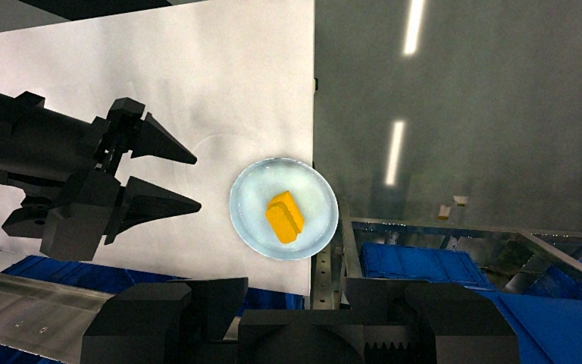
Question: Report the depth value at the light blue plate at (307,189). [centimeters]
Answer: 30.8 cm from the camera.

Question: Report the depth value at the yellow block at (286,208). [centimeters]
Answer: 27.7 cm from the camera.

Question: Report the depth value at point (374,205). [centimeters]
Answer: 107.2 cm from the camera.

